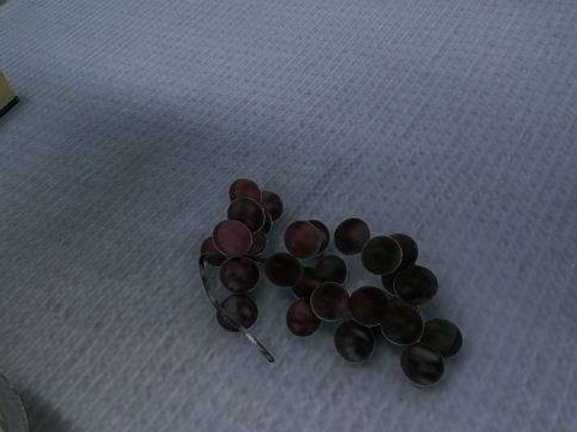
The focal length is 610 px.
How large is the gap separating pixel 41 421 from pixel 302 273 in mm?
140

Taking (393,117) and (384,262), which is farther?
(393,117)

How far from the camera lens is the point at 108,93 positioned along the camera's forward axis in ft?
1.59

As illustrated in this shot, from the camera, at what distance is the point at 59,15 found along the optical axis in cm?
60.5

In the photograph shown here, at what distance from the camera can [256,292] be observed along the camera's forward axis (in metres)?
0.32

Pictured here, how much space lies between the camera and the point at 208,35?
52.3cm

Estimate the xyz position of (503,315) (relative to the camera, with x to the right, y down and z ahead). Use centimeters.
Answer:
(10.1, 4.6, 28.2)

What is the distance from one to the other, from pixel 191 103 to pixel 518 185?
0.24m

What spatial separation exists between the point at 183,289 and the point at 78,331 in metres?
0.06

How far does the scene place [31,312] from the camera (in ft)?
1.10

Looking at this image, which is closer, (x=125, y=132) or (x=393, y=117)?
(x=393, y=117)

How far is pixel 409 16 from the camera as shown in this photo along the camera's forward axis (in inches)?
19.22

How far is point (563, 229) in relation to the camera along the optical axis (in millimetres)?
310

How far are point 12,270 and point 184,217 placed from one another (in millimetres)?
104

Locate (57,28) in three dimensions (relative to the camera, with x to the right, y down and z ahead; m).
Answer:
(-0.220, -0.179, 0.584)

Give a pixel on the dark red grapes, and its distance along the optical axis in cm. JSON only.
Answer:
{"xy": [399, 317], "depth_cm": 25.6}

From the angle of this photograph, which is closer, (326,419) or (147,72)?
(326,419)

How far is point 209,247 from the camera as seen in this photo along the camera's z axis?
327 mm
